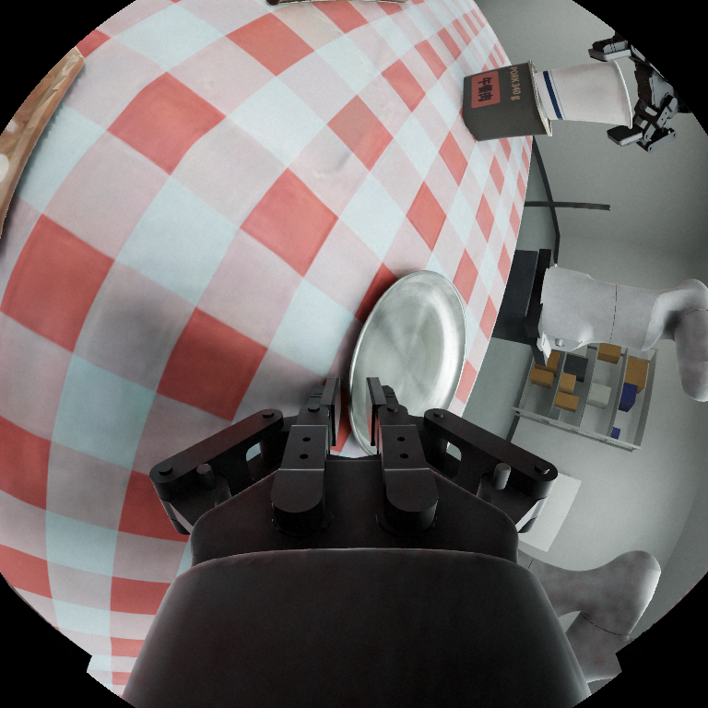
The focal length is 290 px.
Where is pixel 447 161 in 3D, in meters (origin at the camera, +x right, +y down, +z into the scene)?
(0.081, -0.166, 0.200)

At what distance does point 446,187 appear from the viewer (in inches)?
8.06

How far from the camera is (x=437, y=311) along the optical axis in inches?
8.62

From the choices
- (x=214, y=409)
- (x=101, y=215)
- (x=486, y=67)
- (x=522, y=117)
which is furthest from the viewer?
(x=486, y=67)

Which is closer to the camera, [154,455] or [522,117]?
[154,455]

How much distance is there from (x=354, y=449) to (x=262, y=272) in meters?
0.132

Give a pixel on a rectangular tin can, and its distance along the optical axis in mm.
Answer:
(493, 108), 176 mm

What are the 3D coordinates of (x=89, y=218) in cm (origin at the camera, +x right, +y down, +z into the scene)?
(-9.9, -5.1, 6.6)

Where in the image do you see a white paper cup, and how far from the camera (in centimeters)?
(558, 107), 14.2 centimeters

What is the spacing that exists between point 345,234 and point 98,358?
13.6 centimetres

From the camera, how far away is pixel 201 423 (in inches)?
4.60

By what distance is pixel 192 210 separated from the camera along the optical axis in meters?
0.094

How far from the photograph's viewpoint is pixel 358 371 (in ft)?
0.569

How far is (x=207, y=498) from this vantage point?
2.81 inches

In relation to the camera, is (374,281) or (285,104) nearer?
(285,104)

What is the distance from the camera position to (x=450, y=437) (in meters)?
0.098

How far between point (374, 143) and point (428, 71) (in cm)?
13.3

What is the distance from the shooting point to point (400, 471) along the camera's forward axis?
0.220ft

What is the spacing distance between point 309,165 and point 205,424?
0.138 m
